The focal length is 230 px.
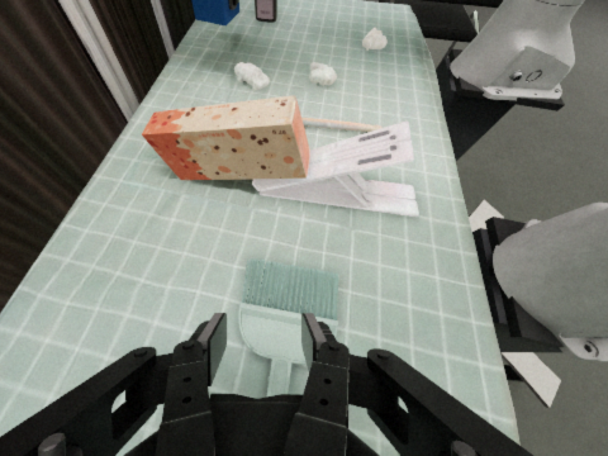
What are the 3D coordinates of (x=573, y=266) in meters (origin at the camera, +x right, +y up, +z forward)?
(0.274, -0.040, 0.305)

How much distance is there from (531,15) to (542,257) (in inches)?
17.99

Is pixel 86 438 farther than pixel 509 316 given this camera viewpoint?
No

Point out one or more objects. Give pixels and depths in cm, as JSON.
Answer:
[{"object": "wooden stick", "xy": [357, 127], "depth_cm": 46.7}, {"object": "crumpled tissue", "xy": [261, 80], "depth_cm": 48.7}, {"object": "speckled box", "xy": [190, 148], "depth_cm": 29.5}]

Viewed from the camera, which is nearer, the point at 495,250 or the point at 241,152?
the point at 241,152

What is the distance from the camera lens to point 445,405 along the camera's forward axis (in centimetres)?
7.9

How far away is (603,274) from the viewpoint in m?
0.286

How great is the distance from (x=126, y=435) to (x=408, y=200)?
0.418 meters

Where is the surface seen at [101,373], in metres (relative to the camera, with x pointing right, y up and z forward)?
(-0.075, -0.053, 0.073)

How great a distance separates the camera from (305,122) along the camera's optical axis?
0.453m

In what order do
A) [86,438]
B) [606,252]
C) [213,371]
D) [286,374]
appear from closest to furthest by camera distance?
[86,438], [213,371], [286,374], [606,252]

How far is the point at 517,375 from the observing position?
90.6 centimetres

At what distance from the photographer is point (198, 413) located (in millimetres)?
57

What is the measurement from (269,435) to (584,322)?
39.4 centimetres

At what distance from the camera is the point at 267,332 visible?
0.903ft

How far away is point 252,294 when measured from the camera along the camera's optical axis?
291 mm

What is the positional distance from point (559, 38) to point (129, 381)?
79.4 cm

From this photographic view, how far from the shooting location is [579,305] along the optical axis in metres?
0.309
